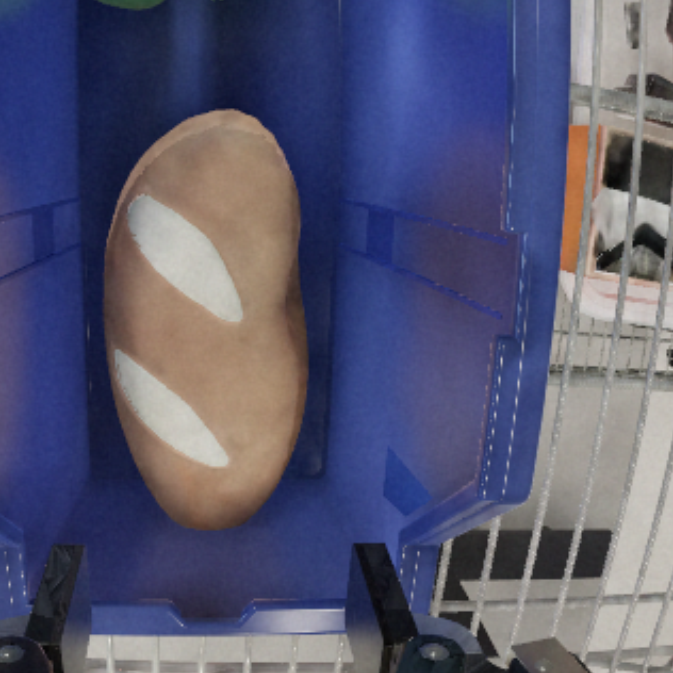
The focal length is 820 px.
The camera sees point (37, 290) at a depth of 230 millimetres.
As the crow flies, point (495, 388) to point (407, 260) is 70 millimetres.
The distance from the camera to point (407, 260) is 229 millimetres.
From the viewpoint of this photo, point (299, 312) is 258 millimetres away.
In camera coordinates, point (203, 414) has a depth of 243 millimetres.
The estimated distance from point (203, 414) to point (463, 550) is 884 millimetres.
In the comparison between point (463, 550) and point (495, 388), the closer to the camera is point (495, 388).
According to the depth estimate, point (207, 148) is 237 millimetres from the camera.
